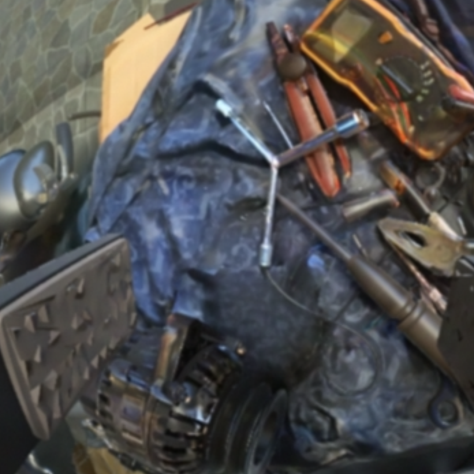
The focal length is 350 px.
[INFO] the orange multimeter at (x=379, y=62) approach depth from the gripper tips: 8 inches.
[INFO] TCP correction for the red handled pliers at (x=302, y=108): Right by 0 inches and up by 3 inches.
[INFO] the alternator at (x=157, y=374) offset above or below gripper aim (wrist camera): Down by 5 inches.
[INFO] sideways alignment to the beige pliers at (x=433, y=253): Right by 4 inches.
